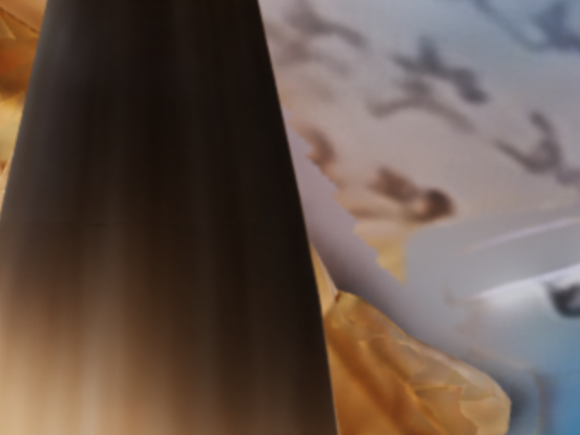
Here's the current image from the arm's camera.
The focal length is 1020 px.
Q: distance from camera to the surface at (392, 351)? In inches, please.
A: 8.3
Q: How far away does the surface at (228, 252) sit from the point where this was shot? In inches, please.
A: 3.1
Q: Compute the depth of the surface at (14, 274) in camera coordinates. In inches, please.
A: 3.1
Q: Depth to the surface at (255, 220), please. In inches, please.
A: 3.1
Q: How far away does the surface at (29, 434) sit from the point where this was shot? In inches, please.
A: 3.3
Q: How far apart, point to point, are the surface at (170, 434) and the surface at (151, 283)? In inches, please.
A: 0.5
Q: Is the surface at (151, 283) out past 7 in from the camera?
A: no
Q: What's the camera's distance to the surface at (170, 434)? In inches, please.
A: 3.3
